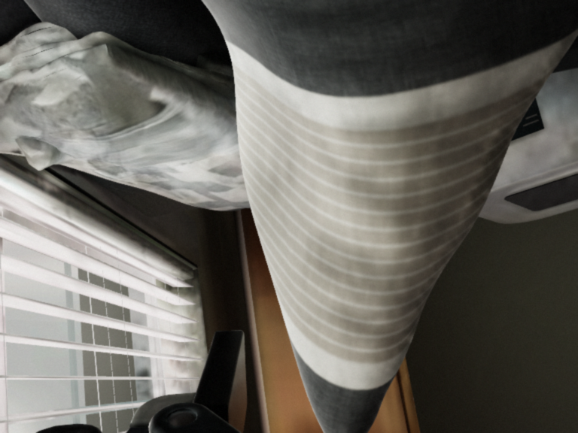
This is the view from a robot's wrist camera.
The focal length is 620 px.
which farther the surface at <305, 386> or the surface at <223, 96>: surface at <223, 96>
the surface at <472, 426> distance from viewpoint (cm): 196.4
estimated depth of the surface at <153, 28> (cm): 45.4
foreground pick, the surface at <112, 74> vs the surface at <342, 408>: surface at <342, 408>
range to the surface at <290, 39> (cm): 18.5
